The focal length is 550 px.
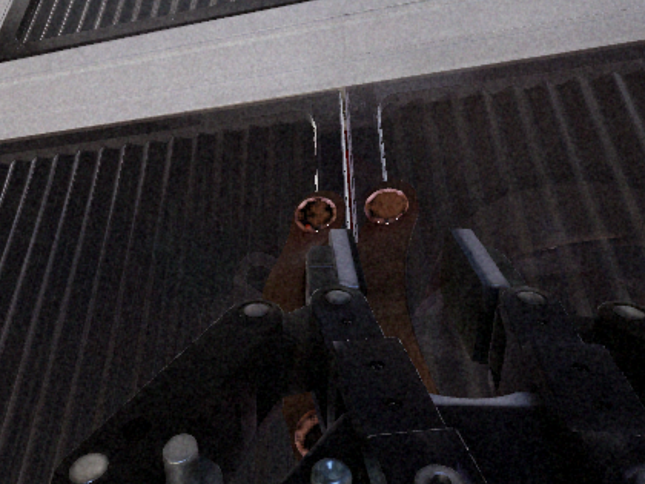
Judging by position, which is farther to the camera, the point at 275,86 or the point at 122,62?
the point at 122,62

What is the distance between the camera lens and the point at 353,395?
0.282ft

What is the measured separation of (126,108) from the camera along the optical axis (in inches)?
9.62

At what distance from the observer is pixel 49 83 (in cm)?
26.3

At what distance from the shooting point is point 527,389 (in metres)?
0.102

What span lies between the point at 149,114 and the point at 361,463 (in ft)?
0.658

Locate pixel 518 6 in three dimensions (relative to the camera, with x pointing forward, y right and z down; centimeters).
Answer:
(23.7, 8.1, -9.8)

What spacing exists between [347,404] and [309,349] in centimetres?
2.9

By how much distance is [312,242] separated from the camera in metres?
0.185

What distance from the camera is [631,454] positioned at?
75 millimetres

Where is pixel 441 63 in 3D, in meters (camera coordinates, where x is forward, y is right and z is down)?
(0.227, 0.048, -0.072)

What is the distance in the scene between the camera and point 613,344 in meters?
0.116

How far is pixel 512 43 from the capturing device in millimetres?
227

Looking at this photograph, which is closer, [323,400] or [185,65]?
[323,400]

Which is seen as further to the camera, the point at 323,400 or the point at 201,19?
the point at 201,19

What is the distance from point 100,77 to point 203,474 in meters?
0.230

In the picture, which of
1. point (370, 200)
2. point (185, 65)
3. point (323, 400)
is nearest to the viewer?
point (323, 400)

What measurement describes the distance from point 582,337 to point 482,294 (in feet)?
0.072

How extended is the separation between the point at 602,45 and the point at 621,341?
0.148 metres

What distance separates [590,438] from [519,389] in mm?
30

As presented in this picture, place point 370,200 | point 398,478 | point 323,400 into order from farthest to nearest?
1. point 370,200
2. point 323,400
3. point 398,478

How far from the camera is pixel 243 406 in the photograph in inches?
4.10

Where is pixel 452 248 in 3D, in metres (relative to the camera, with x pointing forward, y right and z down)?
(0.157, 0.036, 0.002)
